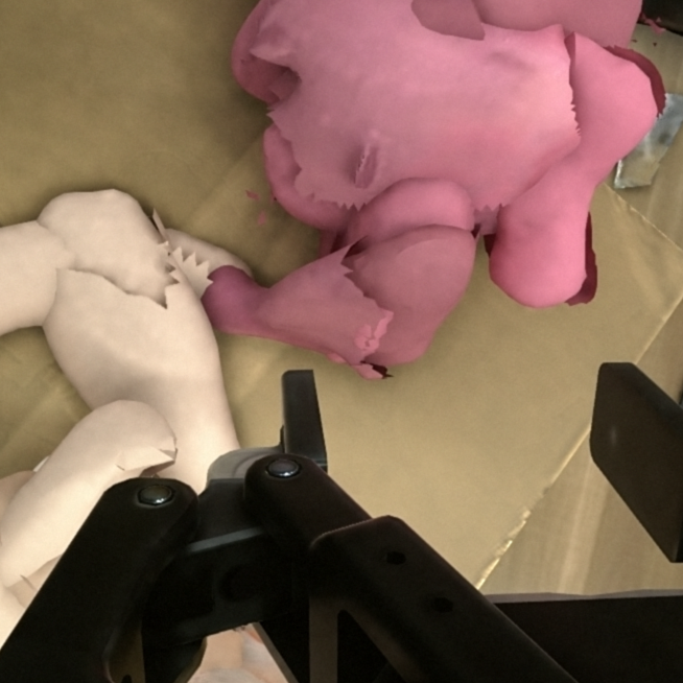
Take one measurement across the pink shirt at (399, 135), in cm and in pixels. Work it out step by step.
Real size ≈ 13.1 cm
Opposite edges: (264, 135), (645, 135)
Apparent size = 645 - 264 = 381 px
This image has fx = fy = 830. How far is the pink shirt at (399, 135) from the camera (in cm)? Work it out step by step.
Depth = focal length * real size / apparent size = 830 * 13.1 / 381 = 28.5 cm
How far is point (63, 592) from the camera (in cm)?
9.6
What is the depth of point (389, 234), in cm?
28.9
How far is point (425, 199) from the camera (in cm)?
28.8
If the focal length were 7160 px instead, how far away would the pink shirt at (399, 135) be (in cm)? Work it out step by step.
Depth = focal length * real size / apparent size = 7160 * 13.1 / 381 = 246.2 cm
